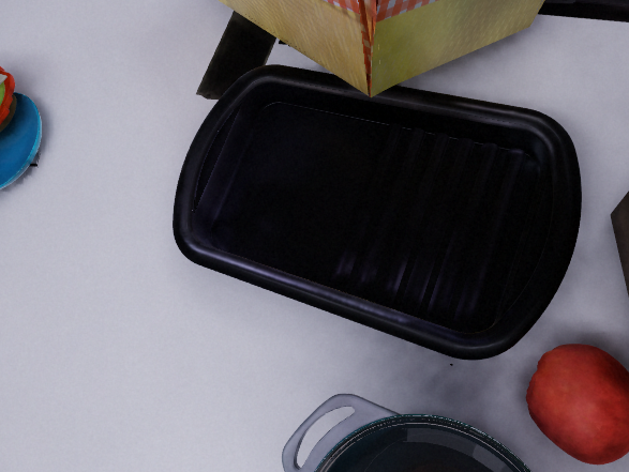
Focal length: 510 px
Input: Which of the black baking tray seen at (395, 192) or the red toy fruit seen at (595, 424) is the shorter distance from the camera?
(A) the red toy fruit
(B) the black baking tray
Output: (A) the red toy fruit
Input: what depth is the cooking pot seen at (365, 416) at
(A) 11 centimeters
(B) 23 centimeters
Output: (B) 23 centimeters
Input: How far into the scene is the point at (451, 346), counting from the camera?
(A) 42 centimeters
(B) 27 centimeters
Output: (B) 27 centimeters
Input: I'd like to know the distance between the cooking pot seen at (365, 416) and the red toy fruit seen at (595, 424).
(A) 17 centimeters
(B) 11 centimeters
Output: (B) 11 centimeters
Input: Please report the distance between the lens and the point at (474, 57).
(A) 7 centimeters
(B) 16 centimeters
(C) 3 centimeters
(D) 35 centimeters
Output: (D) 35 centimeters
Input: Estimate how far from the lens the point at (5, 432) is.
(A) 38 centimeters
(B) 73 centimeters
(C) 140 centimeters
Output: (A) 38 centimeters
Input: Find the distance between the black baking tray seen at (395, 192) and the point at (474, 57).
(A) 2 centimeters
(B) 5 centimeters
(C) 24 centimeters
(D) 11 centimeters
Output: (D) 11 centimeters
